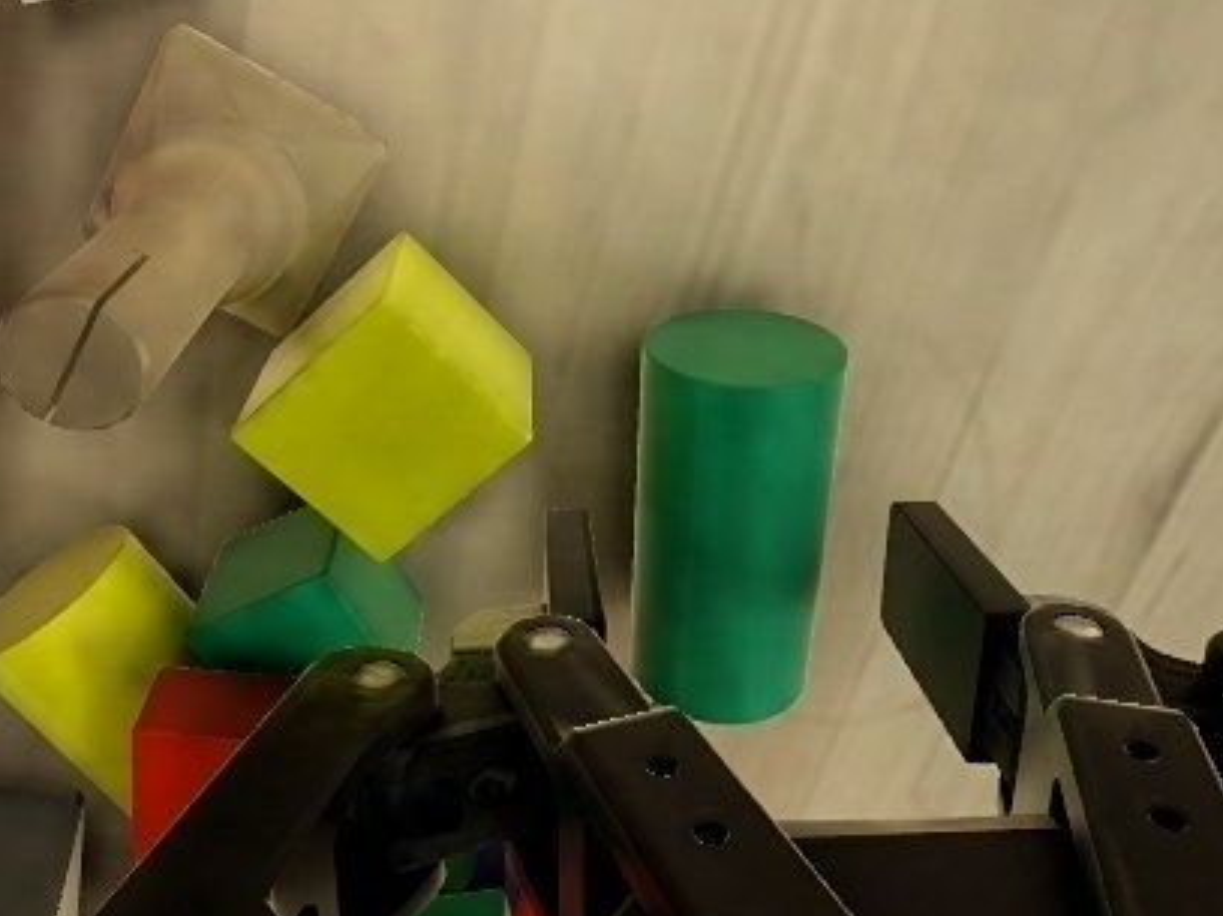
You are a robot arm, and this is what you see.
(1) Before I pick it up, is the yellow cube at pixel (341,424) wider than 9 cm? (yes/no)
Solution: no
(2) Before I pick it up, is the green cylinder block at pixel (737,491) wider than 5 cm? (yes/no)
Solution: no
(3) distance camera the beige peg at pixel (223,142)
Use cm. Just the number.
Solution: 13.5
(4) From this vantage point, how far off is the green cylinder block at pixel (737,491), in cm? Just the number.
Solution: 15.0
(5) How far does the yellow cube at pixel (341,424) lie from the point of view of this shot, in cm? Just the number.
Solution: 14.4
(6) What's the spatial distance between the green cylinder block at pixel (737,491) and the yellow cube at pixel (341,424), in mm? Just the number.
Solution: 55
